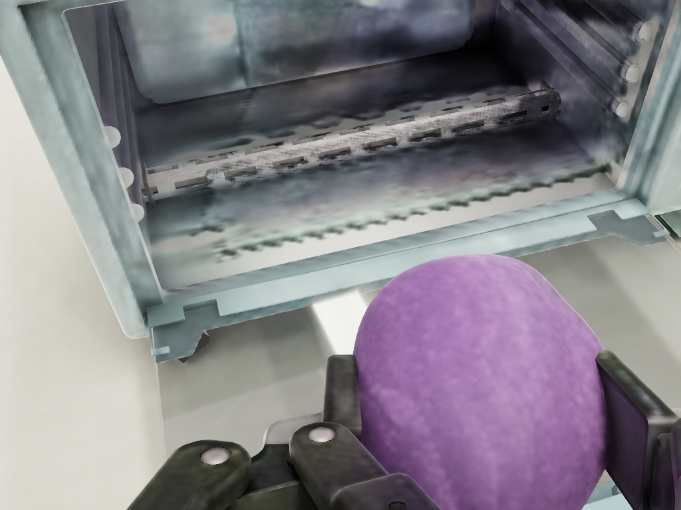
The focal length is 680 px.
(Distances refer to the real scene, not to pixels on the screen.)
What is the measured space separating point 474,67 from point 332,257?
0.638 ft

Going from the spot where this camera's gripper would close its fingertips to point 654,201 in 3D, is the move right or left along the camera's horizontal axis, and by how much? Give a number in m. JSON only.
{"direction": "right", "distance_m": 0.128}

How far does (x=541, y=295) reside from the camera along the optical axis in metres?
0.155

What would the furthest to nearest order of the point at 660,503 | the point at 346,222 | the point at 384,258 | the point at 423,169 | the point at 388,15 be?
1. the point at 388,15
2. the point at 423,169
3. the point at 346,222
4. the point at 384,258
5. the point at 660,503

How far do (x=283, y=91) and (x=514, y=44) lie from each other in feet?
0.490

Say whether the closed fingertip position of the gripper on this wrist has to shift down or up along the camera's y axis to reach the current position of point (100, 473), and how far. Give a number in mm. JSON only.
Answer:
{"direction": "down", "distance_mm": 64}

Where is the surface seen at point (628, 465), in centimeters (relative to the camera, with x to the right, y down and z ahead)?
(5.9, 4.3, 13.8)

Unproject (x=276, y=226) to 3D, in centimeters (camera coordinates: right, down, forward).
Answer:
(-3.2, -1.4, 34.5)

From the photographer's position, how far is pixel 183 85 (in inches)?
16.20

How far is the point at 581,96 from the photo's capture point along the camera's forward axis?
36.9 centimetres

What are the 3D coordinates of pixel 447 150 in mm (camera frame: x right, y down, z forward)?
(61, -59, 383)

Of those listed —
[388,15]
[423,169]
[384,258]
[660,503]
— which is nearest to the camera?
[660,503]

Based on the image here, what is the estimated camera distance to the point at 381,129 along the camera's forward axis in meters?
0.374

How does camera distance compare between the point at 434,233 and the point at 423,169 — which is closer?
the point at 434,233

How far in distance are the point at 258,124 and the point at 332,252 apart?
0.388ft

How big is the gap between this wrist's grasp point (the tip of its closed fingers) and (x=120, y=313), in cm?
17.8

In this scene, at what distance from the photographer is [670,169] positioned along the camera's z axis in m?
0.328

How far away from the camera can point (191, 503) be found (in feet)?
0.334

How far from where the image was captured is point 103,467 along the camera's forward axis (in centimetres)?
29.8

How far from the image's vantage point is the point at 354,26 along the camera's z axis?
41.6 centimetres

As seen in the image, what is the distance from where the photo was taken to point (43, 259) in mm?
391

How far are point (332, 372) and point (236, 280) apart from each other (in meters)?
0.172

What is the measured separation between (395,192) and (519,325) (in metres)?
0.222

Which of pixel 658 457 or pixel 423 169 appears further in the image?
pixel 423 169

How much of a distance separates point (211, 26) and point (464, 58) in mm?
168

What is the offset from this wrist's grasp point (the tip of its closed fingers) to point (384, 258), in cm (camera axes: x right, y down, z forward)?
(-1.0, -3.0, 15.0)
